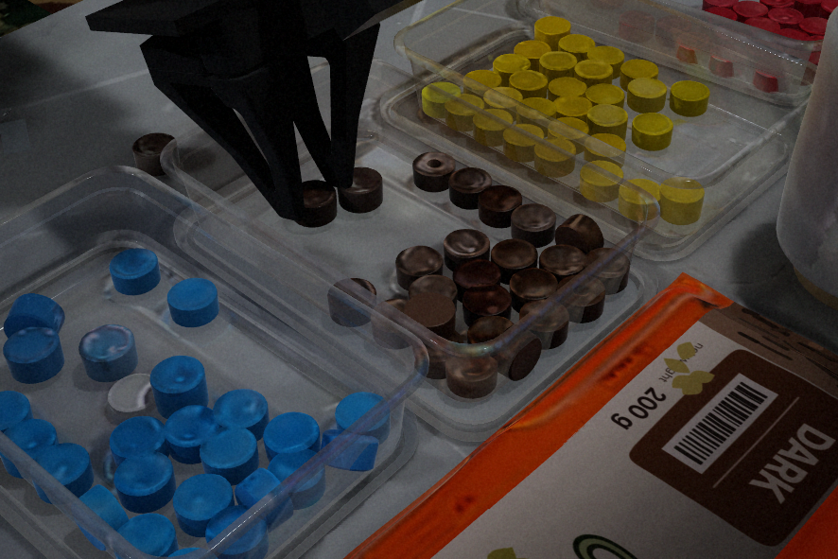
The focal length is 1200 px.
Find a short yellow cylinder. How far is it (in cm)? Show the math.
Position in the image: (641, 96)
Edge pixels: (627, 95), (665, 95)
Apparent size = 665 − 627 = 38 px
True size ≈ 1.8 cm
Depth = focal length × true size / apparent size = 1200 × 1.8 / 38 = 56.8 cm
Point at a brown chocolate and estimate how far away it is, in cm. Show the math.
Position in the image: (458, 240)
Edge pixels: (443, 254), (488, 239)
Apparent size = √((488 − 443)² + (254 − 239)²) = 47 px
True size ≈ 1.9 cm
Depth = focal length × true size / apparent size = 1200 × 1.9 / 47 = 48.5 cm
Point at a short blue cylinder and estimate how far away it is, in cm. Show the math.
Position in the image: (187, 419)
Edge pixels: (174, 459), (203, 405)
Apparent size = √((203 − 174)² + (459 − 405)²) = 61 px
True size ≈ 2.0 cm
Depth = focal length × true size / apparent size = 1200 × 2.0 / 61 = 39.3 cm
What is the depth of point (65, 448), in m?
0.396
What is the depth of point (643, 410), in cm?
40.6
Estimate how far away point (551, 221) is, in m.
0.492
